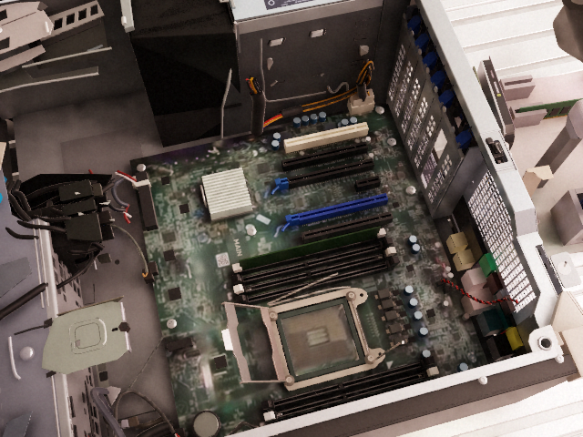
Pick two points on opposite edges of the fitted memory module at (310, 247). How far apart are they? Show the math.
Real span ≈ 13.2 cm
Endpoints: (239, 265), (378, 231)
Span in the image = √((378 - 239)² + (265 - 231)²) = 143 px
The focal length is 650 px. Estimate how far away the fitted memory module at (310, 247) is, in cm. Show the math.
Depth = focal length · real span / span in the image = 650 · 13.2 / 143 = 60.0 cm
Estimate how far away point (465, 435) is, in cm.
57.8
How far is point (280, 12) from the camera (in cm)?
54.5
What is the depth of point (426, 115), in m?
0.583
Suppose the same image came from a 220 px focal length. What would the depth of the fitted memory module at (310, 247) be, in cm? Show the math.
Depth = focal length · real span / span in the image = 220 · 13.2 / 143 = 20.3 cm
